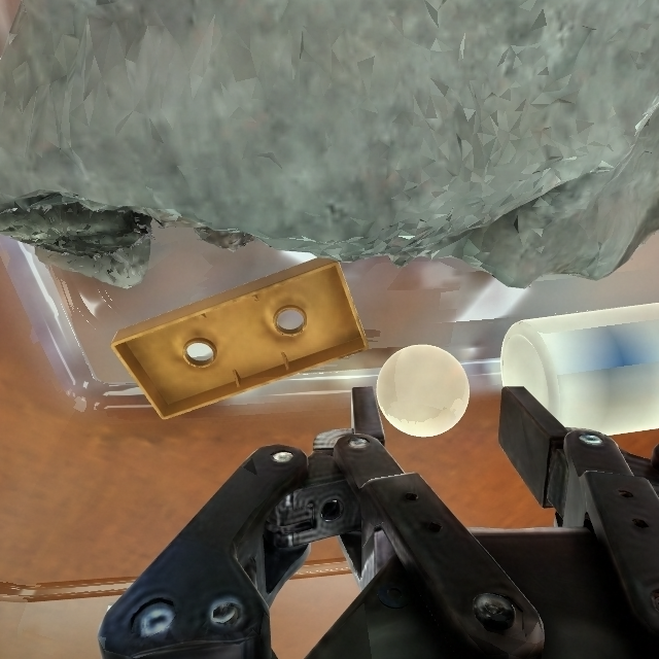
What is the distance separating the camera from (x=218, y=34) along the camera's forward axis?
10.4 centimetres

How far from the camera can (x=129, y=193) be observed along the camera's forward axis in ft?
0.353

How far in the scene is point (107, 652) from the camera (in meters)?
0.066

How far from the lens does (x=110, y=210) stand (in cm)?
13.0

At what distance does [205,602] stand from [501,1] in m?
0.134

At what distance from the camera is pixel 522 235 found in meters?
0.151

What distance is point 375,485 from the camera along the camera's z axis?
9.3cm

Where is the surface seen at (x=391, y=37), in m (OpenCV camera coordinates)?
(0.014, -0.064, 0.108)

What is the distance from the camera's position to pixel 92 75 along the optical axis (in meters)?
0.105

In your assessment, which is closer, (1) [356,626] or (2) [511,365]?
(1) [356,626]

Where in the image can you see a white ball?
[411, 395]

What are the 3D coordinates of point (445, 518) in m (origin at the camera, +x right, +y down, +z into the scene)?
(0.020, 0.032, 0.083)

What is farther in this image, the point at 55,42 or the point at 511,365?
the point at 511,365

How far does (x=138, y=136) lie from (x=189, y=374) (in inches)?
4.31

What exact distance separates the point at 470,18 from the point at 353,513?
4.68 inches

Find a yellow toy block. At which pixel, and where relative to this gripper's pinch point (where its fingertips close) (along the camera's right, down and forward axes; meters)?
(309, 288), offset (-0.043, -0.044, 0.014)

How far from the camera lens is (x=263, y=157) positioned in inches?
4.08

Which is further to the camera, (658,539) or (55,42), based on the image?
(55,42)

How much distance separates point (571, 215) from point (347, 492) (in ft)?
0.341
